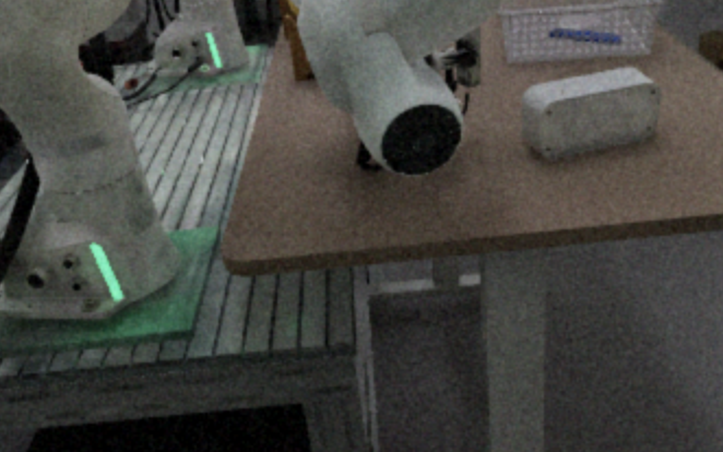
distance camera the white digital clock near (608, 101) approx. 0.76 m
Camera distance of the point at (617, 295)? approx. 1.98 m
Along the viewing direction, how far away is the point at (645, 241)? approx. 2.18 m
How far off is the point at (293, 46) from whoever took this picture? approx. 1.04 m
